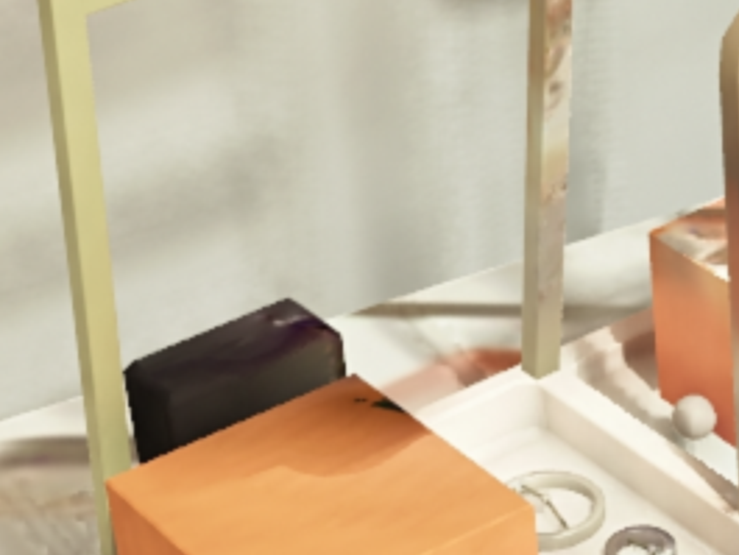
Operator: Find the depth of the white jewelry tray at x=595, y=419. (in cm)
Robot: 53.1 centimetres.
Operator: Give me the range from the camera to pixel x=151, y=361. (in cm)
Robot: 49.0 centimetres.
Operator: Compute the depth of pixel x=559, y=224 in camera coordinates. (in cm)
Robot: 52.3 centimetres.
Operator: For this image, is the camera closer to pixel x=637, y=319 or not, when compared with the black box at x=188, y=400?
Robot: No.
Operator: What's the distance to pixel x=464, y=483 from the camera position (cm)?
Robot: 46.2 centimetres.
Operator: Not the pixel distance, the real one: how far is pixel x=151, y=361 from the white jewelry tray at x=595, y=419 (cm)?
Robot: 9.0 centimetres.
Operator: Range to pixel x=296, y=422 (cm)?
Robot: 48.3 centimetres.
